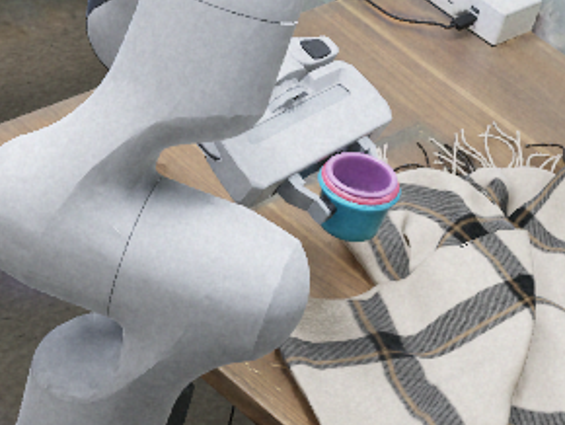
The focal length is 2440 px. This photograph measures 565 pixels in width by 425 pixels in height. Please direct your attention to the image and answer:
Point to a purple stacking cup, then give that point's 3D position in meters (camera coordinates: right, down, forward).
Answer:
[355,170], at (0.065, -0.038, 2.195)

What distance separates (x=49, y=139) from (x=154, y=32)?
11.6cm

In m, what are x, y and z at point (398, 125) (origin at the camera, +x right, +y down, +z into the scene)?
(0.122, -0.092, 2.591)

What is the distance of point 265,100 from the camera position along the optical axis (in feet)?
5.63

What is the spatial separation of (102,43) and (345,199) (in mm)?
254

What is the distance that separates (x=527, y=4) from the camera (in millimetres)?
2760

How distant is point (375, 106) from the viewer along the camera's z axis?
224.1 centimetres

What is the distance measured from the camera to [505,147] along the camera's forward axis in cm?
260.8

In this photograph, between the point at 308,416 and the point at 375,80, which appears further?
the point at 375,80

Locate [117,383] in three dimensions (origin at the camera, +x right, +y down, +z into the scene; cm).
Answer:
(-11.9, 12.4, 176.6)

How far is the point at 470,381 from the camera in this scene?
223.3cm

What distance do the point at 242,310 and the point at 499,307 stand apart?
644 mm

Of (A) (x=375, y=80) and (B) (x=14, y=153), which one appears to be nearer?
(B) (x=14, y=153)

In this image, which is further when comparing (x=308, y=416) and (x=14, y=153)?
(x=308, y=416)

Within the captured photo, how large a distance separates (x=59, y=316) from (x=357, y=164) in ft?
4.74

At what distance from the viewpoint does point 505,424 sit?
87.10 inches

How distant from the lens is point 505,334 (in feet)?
7.50

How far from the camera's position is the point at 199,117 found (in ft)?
5.52
